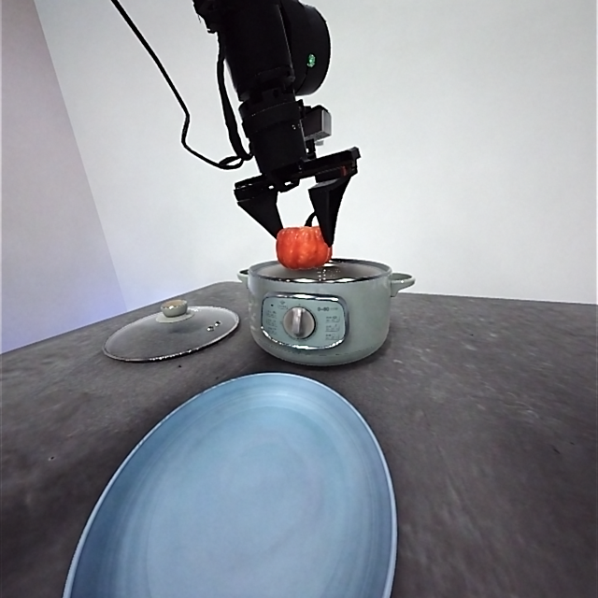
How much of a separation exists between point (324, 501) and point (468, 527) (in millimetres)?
96

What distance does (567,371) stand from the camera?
0.281 metres

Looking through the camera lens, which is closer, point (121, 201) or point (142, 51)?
point (142, 51)

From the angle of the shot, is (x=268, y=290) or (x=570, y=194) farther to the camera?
(x=570, y=194)

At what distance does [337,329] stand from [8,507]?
0.994 ft

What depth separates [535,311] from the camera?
1.598ft

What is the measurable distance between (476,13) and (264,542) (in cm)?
94.8

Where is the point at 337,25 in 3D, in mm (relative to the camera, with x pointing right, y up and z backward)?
(101, 709, -523)

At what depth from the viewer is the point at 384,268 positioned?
0.346 meters

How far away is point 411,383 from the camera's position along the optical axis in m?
0.264

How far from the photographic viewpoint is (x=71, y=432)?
0.207 meters

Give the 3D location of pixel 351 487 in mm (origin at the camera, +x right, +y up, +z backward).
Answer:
(40, -143, -153)

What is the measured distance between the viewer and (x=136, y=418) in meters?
0.221

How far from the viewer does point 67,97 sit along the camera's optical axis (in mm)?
839

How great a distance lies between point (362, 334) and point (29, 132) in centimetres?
140.1

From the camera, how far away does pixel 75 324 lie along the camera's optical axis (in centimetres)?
93.7

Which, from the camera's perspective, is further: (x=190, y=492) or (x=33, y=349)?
(x=33, y=349)
